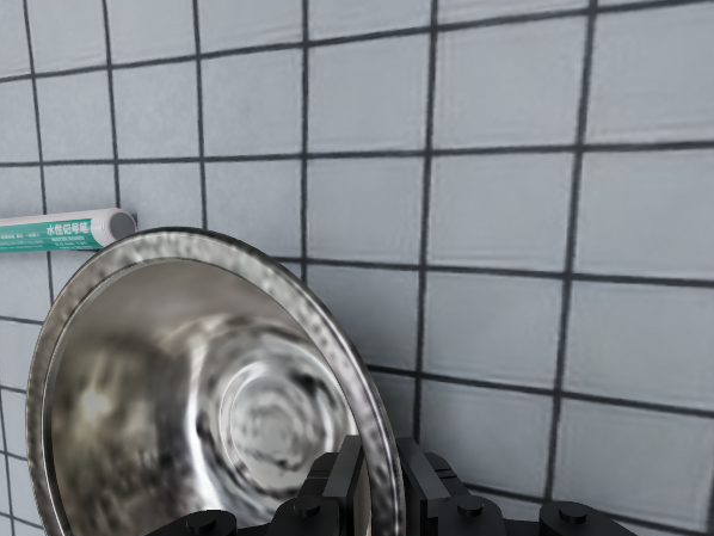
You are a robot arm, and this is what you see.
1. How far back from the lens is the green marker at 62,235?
23.2 cm
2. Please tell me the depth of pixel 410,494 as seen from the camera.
10.6 cm
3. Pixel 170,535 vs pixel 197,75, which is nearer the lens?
Pixel 170,535
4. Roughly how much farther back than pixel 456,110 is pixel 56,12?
7.6 cm
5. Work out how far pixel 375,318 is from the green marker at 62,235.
14.3 cm
